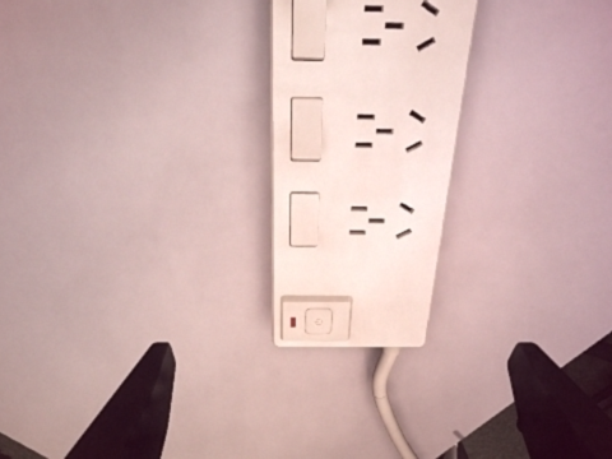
(1) If you measured straight from the white power strip at [337, 247] to the white power cord at [395, 431] with a ruler, what would you get, in centimetres?
Solution: 15.1 cm
(2) What's the depth of point [188, 18] in this frame, in centimetres?
Solution: I'd say 21.5 cm.
(3) what depth is point [466, 378] at
Give it in centimetres.
Solution: About 30.5 cm.
(4) In the actual world, point [494, 321] is how far from point [77, 195], in centimetres?
Solution: 25.5 cm
